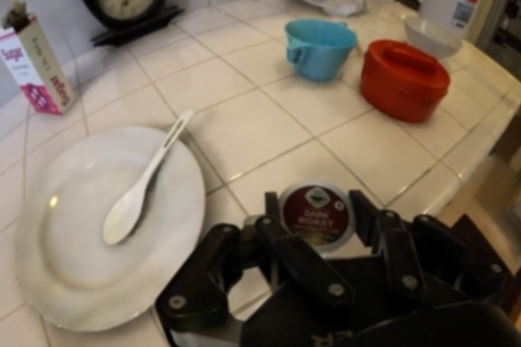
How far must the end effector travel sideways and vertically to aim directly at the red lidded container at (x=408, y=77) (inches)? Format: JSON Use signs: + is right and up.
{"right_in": 6, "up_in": 4}
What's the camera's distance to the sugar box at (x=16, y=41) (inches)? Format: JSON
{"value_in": 8}
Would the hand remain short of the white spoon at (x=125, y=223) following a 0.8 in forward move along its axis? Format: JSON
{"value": true}
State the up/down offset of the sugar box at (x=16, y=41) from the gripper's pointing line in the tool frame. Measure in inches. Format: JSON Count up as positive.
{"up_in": 7}
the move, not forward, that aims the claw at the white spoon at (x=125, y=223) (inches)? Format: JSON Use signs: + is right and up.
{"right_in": -6, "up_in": -1}
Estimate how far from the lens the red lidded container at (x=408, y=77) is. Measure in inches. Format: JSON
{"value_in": 10}
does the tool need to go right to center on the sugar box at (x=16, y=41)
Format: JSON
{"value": false}
